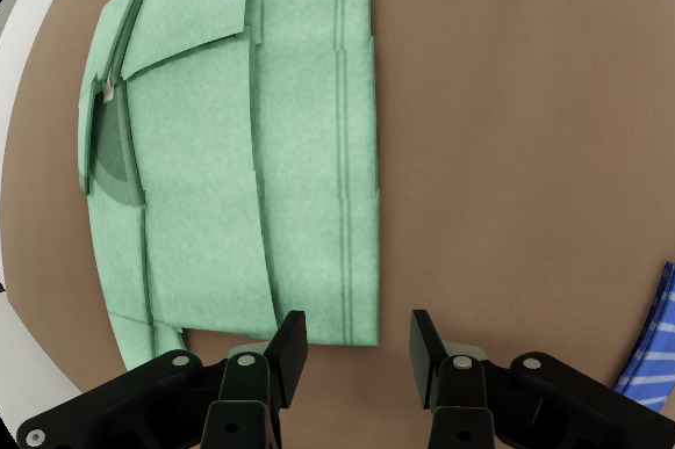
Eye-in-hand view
(1) How far left or right of the fingertips is the surface at <91, 85>?
A) 17.3 cm to the left
B) 17.3 cm to the right
Solution: A
(2) lateral/vertical alignment correction for the surface at <352, 443>
A) 0.7 cm to the left and 12.0 cm down
B) 0.7 cm to the left and 12.0 cm up
Solution: A
(3) how far do I still have to push forward to be even with the surface at <352, 443>
A) 8.0 cm
B) 5.5 cm
C) 3.8 cm
Solution: C
